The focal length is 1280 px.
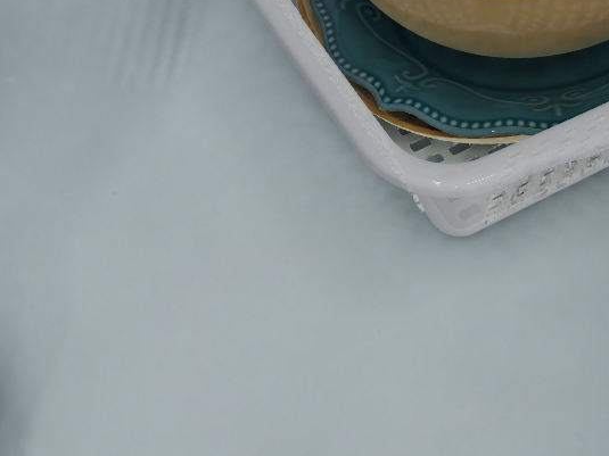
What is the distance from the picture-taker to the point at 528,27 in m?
0.503

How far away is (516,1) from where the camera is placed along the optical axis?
488 millimetres

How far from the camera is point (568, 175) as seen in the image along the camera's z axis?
21.52 inches

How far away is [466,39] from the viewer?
52.1 centimetres

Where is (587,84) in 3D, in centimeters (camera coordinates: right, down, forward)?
(12.4, -6.3, 56.3)

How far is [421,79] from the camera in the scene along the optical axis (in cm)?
57.8

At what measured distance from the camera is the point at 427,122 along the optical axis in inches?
21.83

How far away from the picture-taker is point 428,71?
58.6 cm

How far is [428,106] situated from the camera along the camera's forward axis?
557 mm

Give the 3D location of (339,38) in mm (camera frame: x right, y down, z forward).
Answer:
(16, -88, 592)

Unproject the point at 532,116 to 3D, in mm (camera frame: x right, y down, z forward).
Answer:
(96, -47, 543)

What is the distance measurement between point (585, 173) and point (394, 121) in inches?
3.38

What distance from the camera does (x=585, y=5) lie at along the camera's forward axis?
0.491 metres
